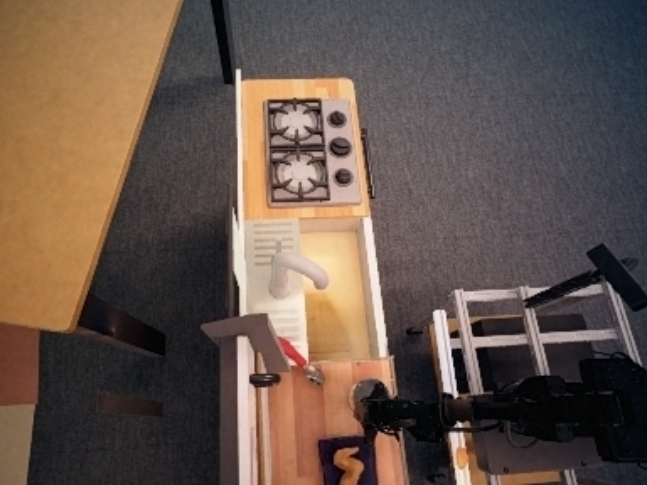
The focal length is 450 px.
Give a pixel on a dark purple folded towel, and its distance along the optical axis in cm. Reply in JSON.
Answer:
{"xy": [371, 479], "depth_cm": 80.6}

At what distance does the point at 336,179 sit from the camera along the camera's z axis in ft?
3.33

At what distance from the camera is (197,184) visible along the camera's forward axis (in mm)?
1570

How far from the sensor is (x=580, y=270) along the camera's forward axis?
5.226ft

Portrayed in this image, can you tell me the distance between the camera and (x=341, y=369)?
0.88 m

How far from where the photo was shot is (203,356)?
136.6 centimetres

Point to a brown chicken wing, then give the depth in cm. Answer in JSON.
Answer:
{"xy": [341, 455], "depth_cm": 79.9}

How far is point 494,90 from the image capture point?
72.54 inches

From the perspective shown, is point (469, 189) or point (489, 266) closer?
point (489, 266)

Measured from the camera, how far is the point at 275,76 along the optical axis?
1.77m

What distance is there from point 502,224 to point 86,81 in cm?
137.4

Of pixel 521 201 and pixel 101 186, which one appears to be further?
pixel 521 201

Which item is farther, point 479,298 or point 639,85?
point 639,85

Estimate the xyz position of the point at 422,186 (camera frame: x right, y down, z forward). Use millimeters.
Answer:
(359, -207, 1653)

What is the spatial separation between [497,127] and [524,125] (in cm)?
11.1

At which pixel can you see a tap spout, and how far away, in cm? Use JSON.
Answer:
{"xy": [317, 273], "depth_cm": 72.4}

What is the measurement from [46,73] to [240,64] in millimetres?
1032

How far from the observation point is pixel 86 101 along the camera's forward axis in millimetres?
823

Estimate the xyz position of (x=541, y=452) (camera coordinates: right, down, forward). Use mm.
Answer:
(389, 376, 819)

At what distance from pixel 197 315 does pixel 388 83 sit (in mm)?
1168

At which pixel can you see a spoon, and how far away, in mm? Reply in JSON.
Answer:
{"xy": [314, 378], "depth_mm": 869}
